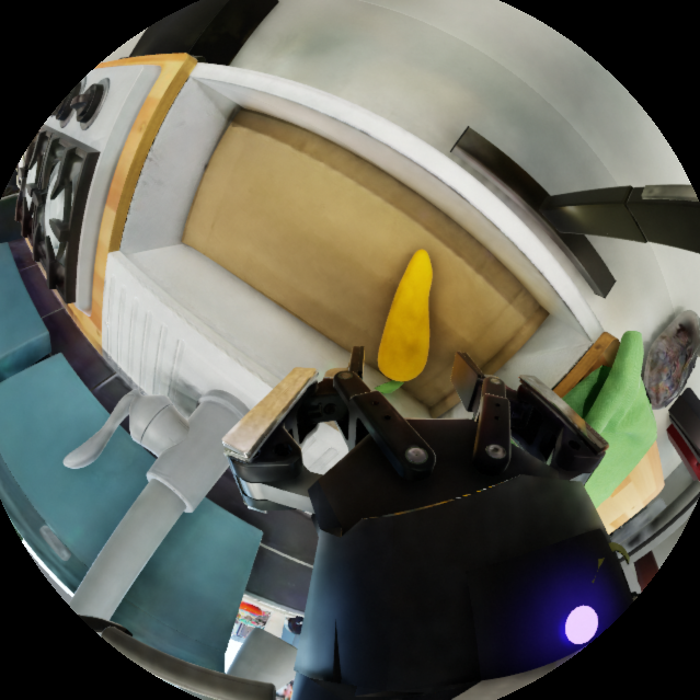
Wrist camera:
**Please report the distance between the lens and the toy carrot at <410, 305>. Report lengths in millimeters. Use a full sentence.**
The toy carrot at <410, 305> lies at roughly 180 millimeters from the camera.

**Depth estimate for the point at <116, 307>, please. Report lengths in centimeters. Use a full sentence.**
Looking through the camera, the point at <116, 307> is about 15.4 centimeters away.

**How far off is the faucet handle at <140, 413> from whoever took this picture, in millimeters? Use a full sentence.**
In camera coordinates, the faucet handle at <140, 413> has a depth of 114 millimeters.

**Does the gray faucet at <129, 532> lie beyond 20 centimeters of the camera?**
no

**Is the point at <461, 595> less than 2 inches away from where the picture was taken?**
yes

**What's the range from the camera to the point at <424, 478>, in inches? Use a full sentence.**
Along the camera's viewing axis, the point at <424, 478> is 2.6 inches out.

